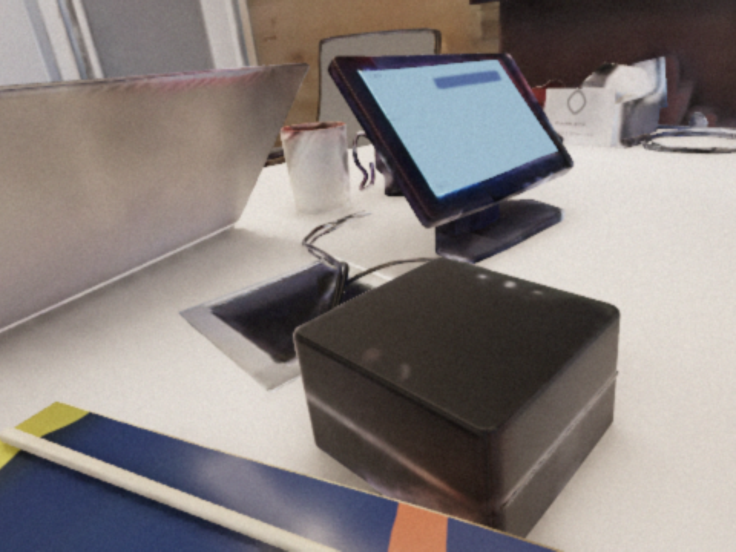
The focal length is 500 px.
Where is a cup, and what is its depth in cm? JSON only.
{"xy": [328, 151], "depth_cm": 63.2}
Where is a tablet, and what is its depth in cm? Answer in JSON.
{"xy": [488, 146], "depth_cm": 51.1}
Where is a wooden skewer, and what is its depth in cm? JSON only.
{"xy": [17, 436], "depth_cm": 20.9}
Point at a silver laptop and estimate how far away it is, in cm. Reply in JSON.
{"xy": [74, 213], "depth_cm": 37.4}
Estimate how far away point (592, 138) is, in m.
0.96
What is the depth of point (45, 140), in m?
0.31
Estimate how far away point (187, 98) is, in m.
0.39
